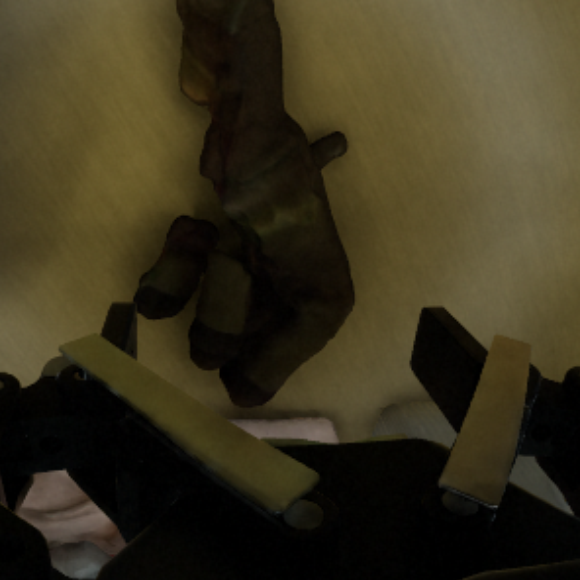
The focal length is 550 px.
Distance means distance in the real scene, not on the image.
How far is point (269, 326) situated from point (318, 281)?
0.149 ft

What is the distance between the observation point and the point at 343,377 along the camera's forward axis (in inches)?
14.09

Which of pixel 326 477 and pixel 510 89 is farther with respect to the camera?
pixel 510 89

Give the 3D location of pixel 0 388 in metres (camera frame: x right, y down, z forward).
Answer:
(-0.056, 0.021, 0.097)

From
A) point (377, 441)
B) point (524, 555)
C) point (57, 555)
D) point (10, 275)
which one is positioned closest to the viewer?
point (524, 555)

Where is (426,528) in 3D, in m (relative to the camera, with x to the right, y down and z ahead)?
(0.022, 0.036, 0.078)

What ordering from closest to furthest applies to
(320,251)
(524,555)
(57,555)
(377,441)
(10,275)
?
1. (524,555)
2. (377,441)
3. (320,251)
4. (10,275)
5. (57,555)

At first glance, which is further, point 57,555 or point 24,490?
point 57,555

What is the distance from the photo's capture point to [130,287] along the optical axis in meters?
0.307

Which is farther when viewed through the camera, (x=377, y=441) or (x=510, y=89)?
(x=510, y=89)

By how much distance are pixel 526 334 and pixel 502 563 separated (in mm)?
326

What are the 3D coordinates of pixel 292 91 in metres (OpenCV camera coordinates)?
(0.004, -0.103, 0.275)

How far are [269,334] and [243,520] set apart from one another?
0.224 meters

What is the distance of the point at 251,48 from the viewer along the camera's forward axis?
8.77 inches

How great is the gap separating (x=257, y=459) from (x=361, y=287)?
25.8 centimetres

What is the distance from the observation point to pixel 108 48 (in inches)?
9.77

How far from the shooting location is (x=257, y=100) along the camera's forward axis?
0.772 feet

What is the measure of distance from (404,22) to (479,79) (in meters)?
0.056

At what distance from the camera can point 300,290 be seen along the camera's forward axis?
274 millimetres

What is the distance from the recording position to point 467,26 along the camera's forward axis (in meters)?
0.275

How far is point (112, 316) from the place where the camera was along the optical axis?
13.9 centimetres

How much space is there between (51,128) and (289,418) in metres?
0.237

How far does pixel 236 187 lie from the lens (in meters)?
0.249
